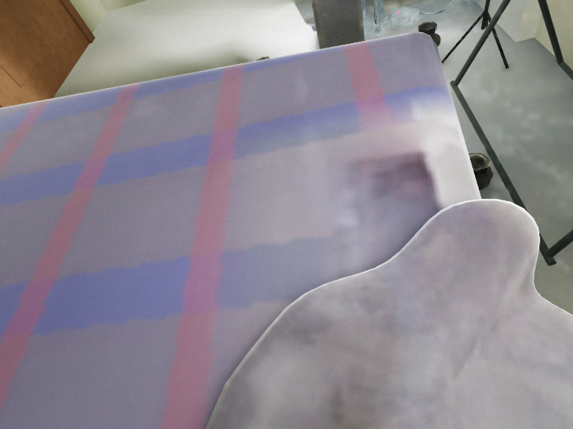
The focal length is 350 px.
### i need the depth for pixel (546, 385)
~0.214 metres

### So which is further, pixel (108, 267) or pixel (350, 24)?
Pixel (350, 24)

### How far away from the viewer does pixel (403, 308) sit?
~0.265 metres

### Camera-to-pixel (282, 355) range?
~0.287 metres

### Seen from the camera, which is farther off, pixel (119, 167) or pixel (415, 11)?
Pixel (415, 11)

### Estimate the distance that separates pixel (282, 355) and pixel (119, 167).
~0.439 metres

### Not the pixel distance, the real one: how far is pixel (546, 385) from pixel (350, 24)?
~0.876 metres

